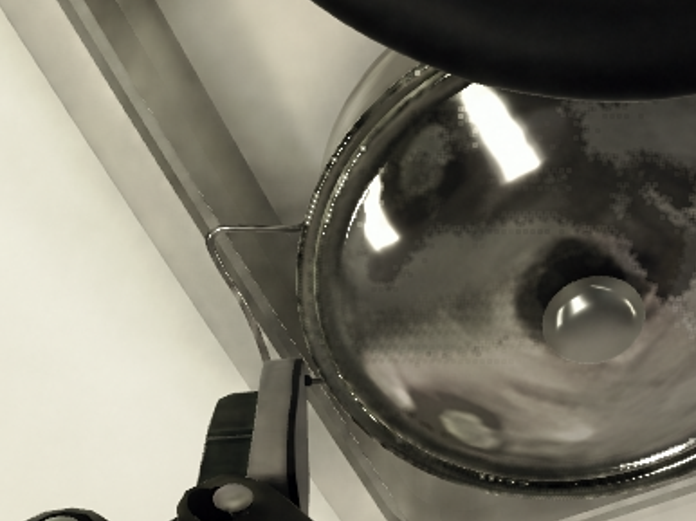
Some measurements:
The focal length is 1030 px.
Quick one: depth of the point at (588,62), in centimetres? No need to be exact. ~8 cm
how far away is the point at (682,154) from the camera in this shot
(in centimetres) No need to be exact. ~17 cm
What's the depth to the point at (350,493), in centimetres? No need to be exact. ~23 cm
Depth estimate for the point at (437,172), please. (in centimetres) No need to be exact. ~17 cm
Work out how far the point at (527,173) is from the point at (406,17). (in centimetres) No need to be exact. ~9 cm
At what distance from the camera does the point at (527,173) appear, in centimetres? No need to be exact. ~17 cm
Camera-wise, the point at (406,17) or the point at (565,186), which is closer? The point at (406,17)
